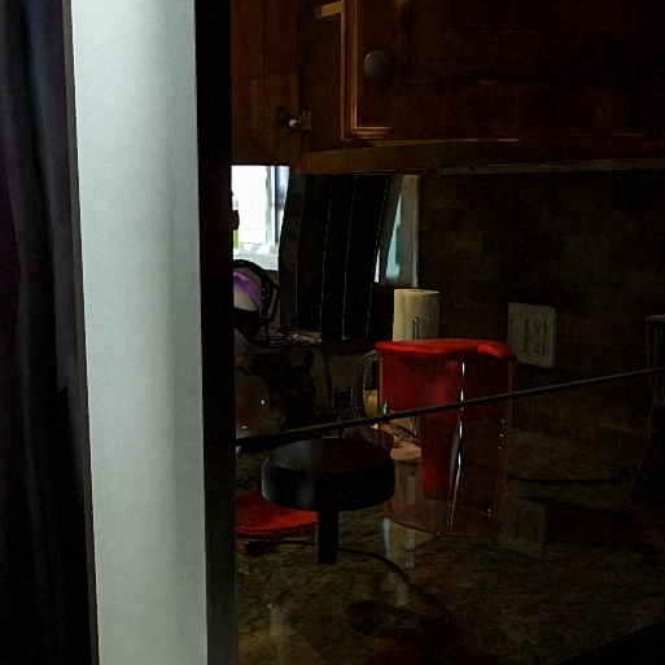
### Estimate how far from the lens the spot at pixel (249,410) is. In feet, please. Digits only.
4.5

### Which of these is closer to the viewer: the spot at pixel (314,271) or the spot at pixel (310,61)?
spot at pixel (310,61)

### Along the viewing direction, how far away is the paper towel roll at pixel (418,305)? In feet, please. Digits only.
5.7

